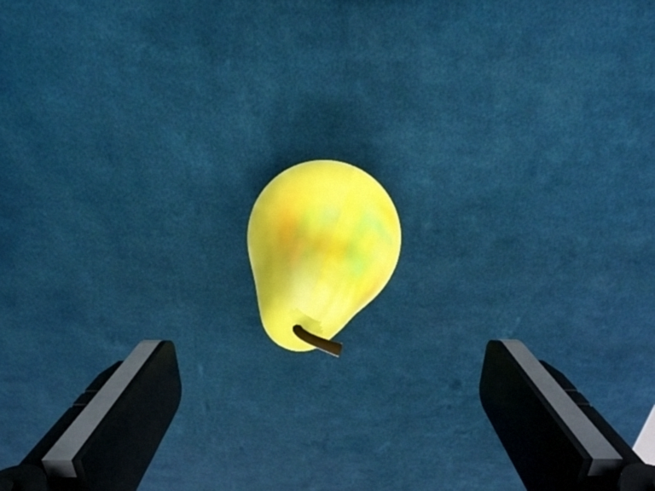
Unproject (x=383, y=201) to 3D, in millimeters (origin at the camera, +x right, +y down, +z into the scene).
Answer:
(23, -18, 146)

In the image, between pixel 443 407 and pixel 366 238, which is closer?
pixel 366 238

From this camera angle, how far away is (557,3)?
0.526 ft

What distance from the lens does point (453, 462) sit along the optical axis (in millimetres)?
272

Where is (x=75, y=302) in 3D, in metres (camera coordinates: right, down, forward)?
(-0.158, 0.036, 0.222)

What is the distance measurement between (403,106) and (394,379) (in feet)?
0.574

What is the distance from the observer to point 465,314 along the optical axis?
223mm

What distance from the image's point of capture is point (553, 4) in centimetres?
16.0

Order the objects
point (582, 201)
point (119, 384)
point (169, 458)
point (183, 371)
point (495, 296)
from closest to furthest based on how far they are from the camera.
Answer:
point (119, 384) → point (582, 201) → point (495, 296) → point (183, 371) → point (169, 458)

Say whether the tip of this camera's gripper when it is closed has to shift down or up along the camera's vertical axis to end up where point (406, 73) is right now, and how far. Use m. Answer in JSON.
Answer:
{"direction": "up", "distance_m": 0.115}

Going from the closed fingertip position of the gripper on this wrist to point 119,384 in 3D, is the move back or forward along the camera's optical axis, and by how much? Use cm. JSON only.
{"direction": "back", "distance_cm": 2.7}

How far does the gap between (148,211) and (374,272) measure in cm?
13.8

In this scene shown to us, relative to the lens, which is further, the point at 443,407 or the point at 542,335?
the point at 443,407

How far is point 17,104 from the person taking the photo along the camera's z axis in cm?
17.8

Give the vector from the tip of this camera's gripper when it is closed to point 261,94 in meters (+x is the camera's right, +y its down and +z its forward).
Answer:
(-0.034, -0.107, 0.072)

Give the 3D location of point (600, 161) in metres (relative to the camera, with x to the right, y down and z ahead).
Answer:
(0.144, -0.044, 0.186)

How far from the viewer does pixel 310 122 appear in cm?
18.0

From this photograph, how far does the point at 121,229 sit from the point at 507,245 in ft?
0.733

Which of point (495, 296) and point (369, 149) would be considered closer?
point (369, 149)

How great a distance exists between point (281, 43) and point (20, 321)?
0.236 meters

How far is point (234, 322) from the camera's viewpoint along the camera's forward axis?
0.226 m

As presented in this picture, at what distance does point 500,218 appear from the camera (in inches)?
7.82

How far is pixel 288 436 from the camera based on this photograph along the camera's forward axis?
0.264 m

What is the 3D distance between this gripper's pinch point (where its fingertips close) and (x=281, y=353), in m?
0.141

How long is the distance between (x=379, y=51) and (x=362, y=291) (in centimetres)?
11.6

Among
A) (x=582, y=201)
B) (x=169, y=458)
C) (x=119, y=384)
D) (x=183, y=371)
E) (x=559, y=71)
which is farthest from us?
(x=169, y=458)

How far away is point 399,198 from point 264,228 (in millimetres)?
88
